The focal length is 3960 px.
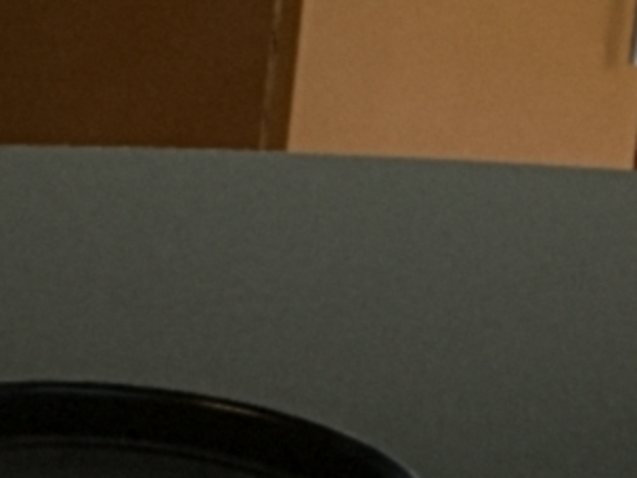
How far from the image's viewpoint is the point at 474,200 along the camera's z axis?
0.735m

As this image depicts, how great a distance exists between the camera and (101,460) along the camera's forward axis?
551 millimetres

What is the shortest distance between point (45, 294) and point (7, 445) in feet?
0.298

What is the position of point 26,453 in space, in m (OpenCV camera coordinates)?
(-0.041, 0.030, 0.550)

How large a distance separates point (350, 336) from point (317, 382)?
29 mm

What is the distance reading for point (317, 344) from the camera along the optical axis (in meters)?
0.628

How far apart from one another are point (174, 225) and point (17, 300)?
0.064 m

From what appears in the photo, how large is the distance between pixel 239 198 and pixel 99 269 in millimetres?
64

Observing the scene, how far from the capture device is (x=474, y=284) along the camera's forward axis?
0.675 meters

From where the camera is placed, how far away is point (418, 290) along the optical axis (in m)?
0.667

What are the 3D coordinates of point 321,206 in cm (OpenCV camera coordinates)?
(0.1, -0.6, 71.7)

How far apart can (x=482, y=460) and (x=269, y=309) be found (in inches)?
3.07

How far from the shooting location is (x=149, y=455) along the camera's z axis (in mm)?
555

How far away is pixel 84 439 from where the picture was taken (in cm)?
55.9

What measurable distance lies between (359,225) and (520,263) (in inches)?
1.26

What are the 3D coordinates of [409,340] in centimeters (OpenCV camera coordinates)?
(1.5, 1.6, 63.6)

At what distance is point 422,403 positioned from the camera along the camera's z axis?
60.2 cm

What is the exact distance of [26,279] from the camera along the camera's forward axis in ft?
2.121
